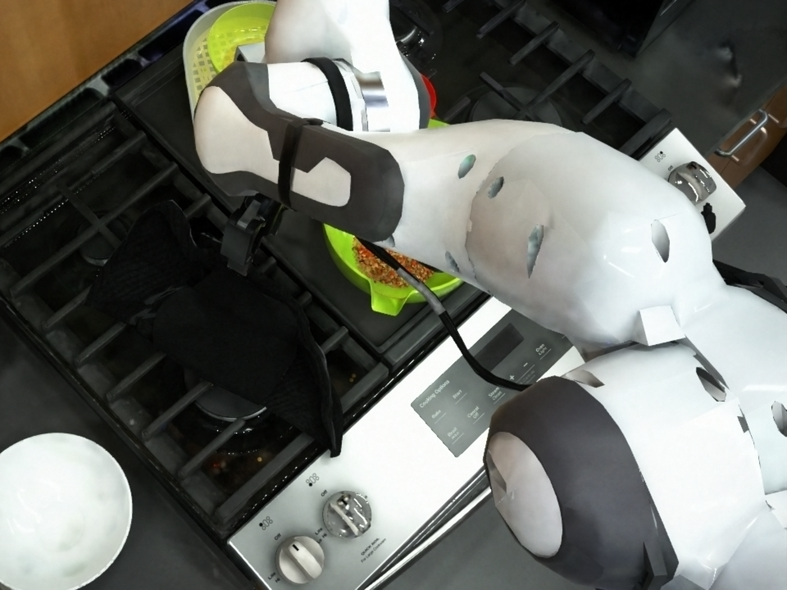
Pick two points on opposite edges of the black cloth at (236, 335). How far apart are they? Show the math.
True size ≈ 13.0 cm
Edge pixels: (208, 381), (271, 280)
Apparent size = √((271 - 208)² + (381 - 280)²) = 119 px
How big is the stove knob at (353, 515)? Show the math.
True size ≈ 5.2 cm
Edge pixels: (322, 515), (371, 515)
Apparent size = 371 - 322 = 49 px
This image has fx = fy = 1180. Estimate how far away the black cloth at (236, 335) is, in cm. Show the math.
Depth = focal length × true size / apparent size = 1180 × 13.0 / 119 = 128.9 cm
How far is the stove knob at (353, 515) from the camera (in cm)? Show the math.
Depth = focal length × true size / apparent size = 1180 × 5.2 / 49 = 125.2 cm
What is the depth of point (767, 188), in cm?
250.0
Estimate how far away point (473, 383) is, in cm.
133.5
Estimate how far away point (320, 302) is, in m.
1.412
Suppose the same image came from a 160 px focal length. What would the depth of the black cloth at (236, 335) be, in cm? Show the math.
Depth = focal length × true size / apparent size = 160 × 13.0 / 119 = 17.5 cm
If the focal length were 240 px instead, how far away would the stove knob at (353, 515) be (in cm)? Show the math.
Depth = focal length × true size / apparent size = 240 × 5.2 / 49 = 25.5 cm
